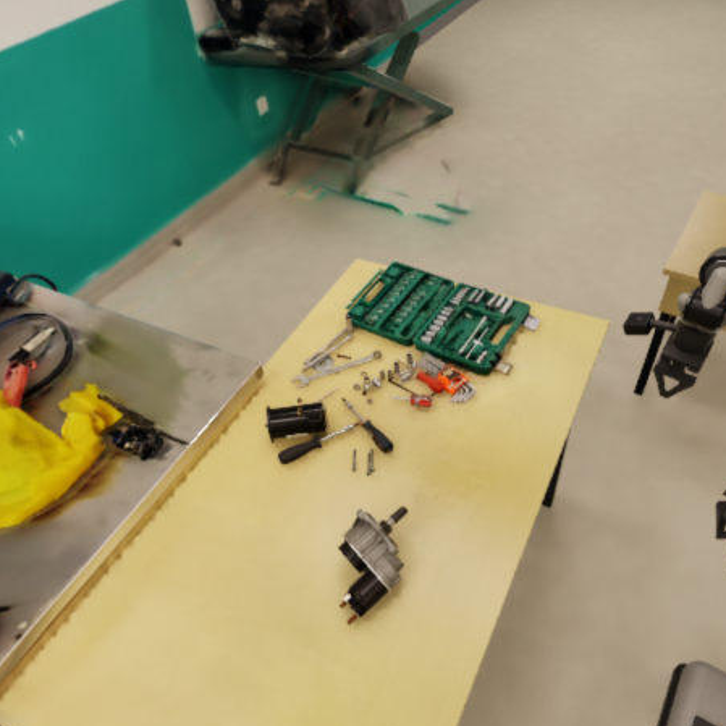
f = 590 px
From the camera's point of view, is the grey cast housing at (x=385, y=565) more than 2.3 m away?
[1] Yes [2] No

[2]

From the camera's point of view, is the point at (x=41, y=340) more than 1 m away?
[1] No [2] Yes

[2]

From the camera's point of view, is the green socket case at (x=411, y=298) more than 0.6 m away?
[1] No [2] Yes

[2]

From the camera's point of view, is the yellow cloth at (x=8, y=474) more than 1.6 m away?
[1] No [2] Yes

[1]

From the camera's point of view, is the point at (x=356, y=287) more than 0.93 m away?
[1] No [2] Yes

[2]

